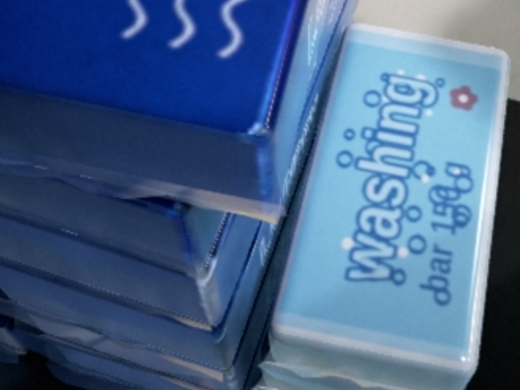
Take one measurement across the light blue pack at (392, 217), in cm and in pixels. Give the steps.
True size: about 5.0 cm
Endpoints: (298, 199), (491, 237)
Size in the image = sqrt((491 - 298)^2 + (237 - 199)^2) = 197 px
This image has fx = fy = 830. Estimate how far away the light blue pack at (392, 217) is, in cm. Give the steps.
Distance = focal length * true size / size in the image = 830 * 5.0 / 197 = 21.1 cm
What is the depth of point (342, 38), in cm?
24.6
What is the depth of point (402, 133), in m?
0.227
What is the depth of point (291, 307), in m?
0.198
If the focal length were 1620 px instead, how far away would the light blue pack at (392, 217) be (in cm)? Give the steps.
Distance = focal length * true size / size in the image = 1620 * 5.0 / 197 = 41.1 cm
